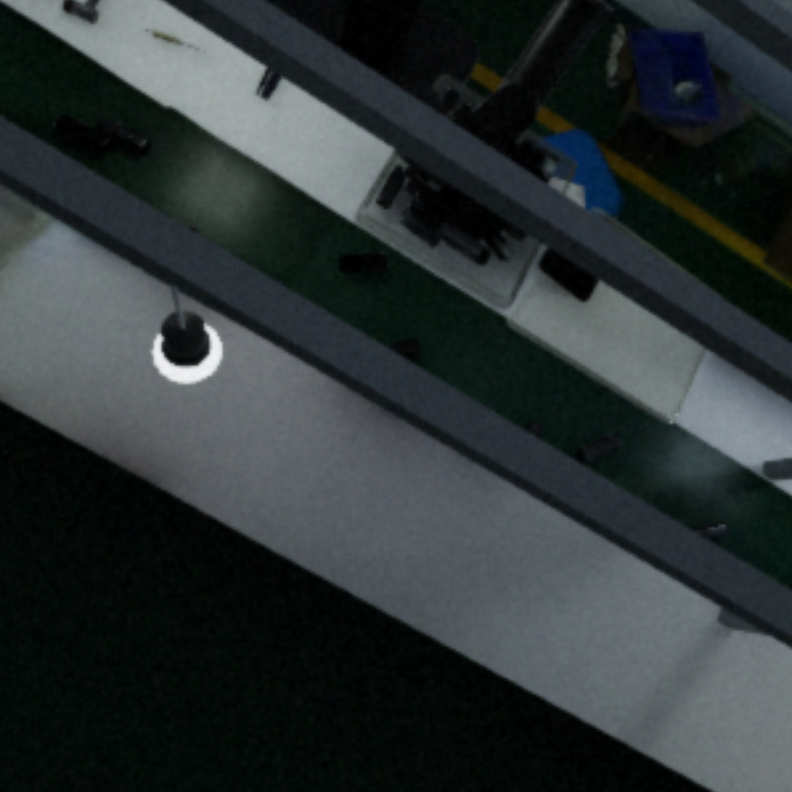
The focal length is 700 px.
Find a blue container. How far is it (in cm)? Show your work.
Pixel: (660, 62)
Opposite edges: (656, 29), (678, 126)
Apparent span = √((678 - 656)² + (126 - 29)²) = 99 px
True span ≈ 35.1 cm
Distance from the camera = focal length × true span / apparent span = 700 × 35.1 / 99 = 248.2 cm
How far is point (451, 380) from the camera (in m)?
1.43
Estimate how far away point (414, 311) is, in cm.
144.8
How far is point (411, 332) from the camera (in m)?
1.43
